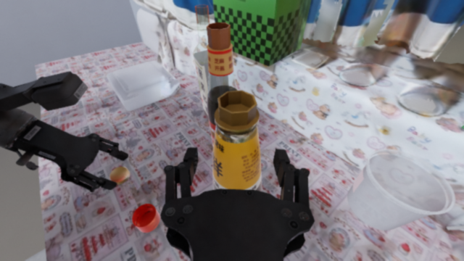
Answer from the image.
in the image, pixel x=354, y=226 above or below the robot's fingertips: below
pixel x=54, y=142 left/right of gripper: left
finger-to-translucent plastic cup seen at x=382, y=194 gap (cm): 23.4
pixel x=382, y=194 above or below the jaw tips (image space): below
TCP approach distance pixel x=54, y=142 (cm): 9.7
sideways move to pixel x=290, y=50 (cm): right 12.9
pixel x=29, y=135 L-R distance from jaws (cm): left 30.3
